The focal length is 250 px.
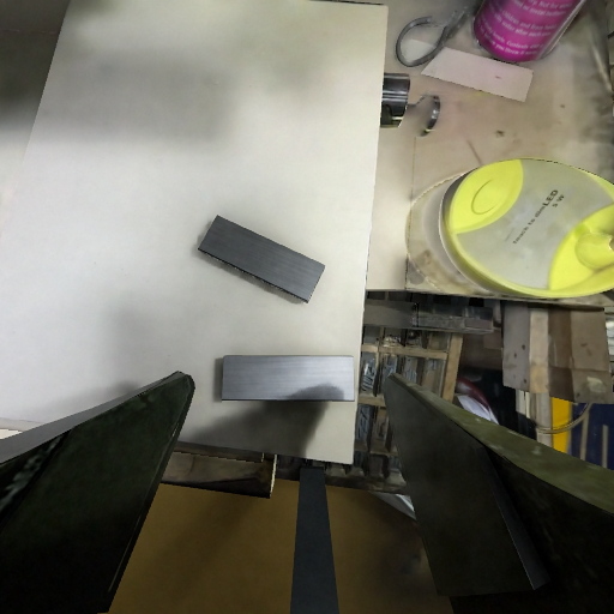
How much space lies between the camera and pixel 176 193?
156mm

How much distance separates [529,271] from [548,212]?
6.9cm

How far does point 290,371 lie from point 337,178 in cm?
11.9

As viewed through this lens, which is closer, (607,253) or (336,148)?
(336,148)

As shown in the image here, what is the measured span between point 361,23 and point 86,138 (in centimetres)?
19.7

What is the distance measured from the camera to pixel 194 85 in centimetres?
16.6

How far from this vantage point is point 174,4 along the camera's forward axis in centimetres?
17.4

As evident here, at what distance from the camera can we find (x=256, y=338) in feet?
0.47

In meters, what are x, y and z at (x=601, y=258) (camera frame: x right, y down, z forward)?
(0.259, -0.043, 0.222)

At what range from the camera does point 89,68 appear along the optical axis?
6.61 inches

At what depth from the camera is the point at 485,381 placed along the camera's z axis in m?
0.58

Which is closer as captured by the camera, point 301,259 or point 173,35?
point 301,259

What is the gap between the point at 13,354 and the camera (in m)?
0.14

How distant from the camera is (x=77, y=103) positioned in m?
0.17

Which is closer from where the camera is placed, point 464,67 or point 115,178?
point 115,178

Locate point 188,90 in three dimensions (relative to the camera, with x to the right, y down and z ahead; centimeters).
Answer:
(-7.7, -14.2, 16.5)

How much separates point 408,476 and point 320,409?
0.06m
